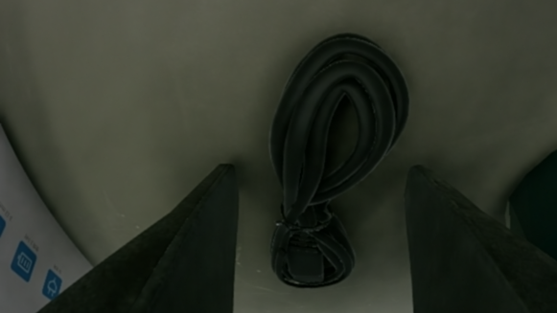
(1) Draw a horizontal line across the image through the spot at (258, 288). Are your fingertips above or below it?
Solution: In the image, the fingertips are above the spot at (258, 288).
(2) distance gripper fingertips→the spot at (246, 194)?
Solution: Estimated at 2.6 centimeters.
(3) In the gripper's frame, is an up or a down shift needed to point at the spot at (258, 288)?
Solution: In the gripper's frame, the vertical direction toward the spot at (258, 288) is down.
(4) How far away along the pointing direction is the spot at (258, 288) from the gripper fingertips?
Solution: The spot at (258, 288): 3.9 centimeters.
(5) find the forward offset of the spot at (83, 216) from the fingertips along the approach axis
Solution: About 1.3 centimeters along the axis.
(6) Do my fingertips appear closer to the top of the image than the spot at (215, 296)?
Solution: Yes.
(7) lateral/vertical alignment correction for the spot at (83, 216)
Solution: Just 11.2 centimeters to the left and 1.9 centimeters down.
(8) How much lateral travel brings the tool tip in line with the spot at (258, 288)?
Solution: Around 3.4 centimeters to the left.
